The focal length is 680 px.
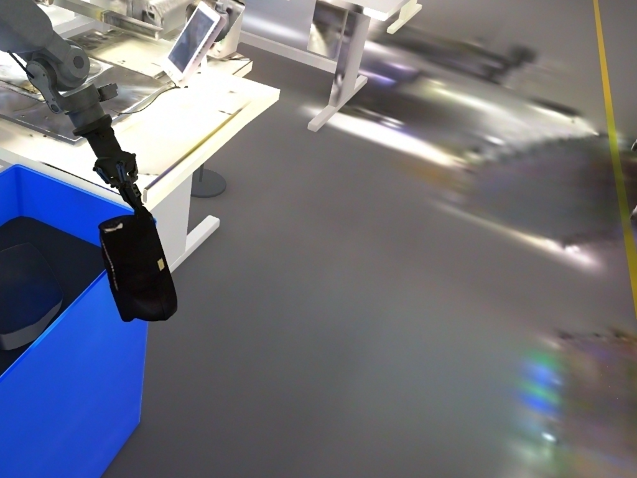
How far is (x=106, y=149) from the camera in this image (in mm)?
1283

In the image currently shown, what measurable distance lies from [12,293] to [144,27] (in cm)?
120.2

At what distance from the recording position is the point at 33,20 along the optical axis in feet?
3.709

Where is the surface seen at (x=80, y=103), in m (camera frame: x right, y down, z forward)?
(-0.431, -0.245, 1.237)

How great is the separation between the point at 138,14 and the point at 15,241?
44.94 inches

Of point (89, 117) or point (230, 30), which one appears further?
point (230, 30)

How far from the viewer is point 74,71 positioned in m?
1.209

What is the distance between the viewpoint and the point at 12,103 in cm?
185.4

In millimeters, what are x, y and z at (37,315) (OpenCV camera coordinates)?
(-570, 156, 1383)

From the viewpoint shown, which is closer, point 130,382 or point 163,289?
point 163,289

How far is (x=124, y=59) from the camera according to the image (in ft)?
7.253

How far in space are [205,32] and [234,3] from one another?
1.799 feet

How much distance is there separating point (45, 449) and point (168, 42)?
148.0 cm

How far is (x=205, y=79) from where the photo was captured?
2.076m

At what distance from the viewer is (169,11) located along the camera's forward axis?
2453 mm

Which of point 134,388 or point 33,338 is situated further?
point 134,388

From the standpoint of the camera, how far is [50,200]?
1711mm

